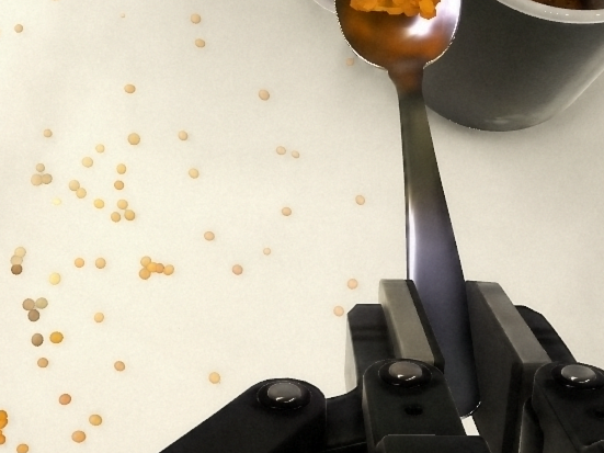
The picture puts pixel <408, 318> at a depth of 14 centimeters.
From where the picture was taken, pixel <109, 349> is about 32 centimeters away.
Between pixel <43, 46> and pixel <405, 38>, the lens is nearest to pixel <405, 38>.
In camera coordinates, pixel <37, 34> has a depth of 35 centimeters.
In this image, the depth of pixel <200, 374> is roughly 32 centimeters.
